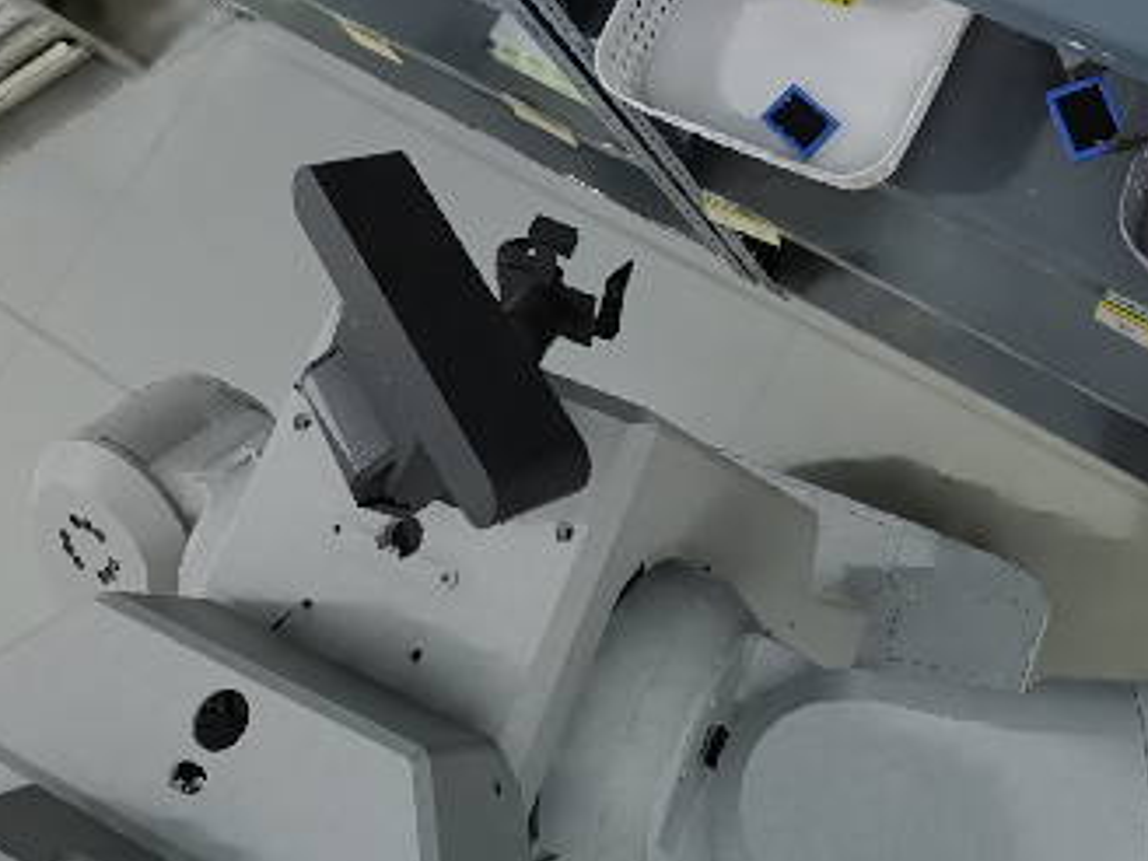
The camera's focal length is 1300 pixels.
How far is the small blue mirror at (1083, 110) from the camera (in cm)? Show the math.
Real span: about 5.3 cm
Opposite edges: (1073, 84), (1101, 153)
Span in the image = sqrt((1101 - 1073)^2 + (153 - 84)^2) = 74 px
Depth = focal length * real span / span in the image = 1300 * 5.3 / 74 = 93.1 cm
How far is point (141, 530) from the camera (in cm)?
69.8
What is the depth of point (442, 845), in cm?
48.2
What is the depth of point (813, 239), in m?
1.428
